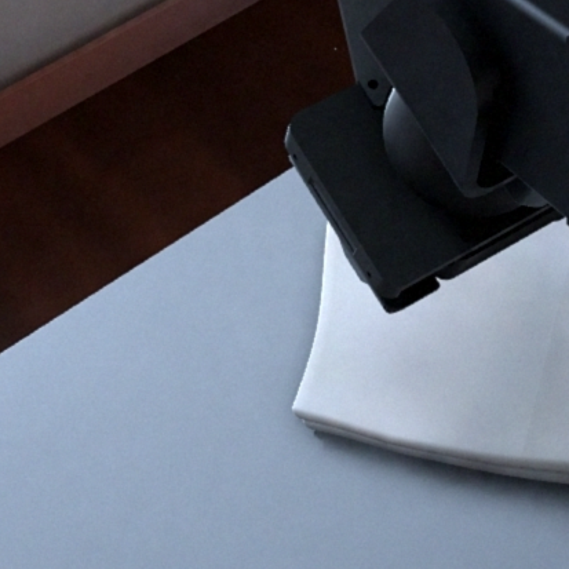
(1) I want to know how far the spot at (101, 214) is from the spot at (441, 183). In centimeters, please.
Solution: 132.7 cm.
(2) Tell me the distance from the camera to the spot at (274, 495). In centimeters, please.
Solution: 61.2 cm.
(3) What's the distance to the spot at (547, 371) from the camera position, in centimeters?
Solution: 61.3 cm.
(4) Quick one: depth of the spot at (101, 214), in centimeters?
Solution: 167.2 cm.
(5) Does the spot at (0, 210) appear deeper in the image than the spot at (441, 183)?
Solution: Yes.
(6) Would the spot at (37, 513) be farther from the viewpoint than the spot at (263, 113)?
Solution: No.
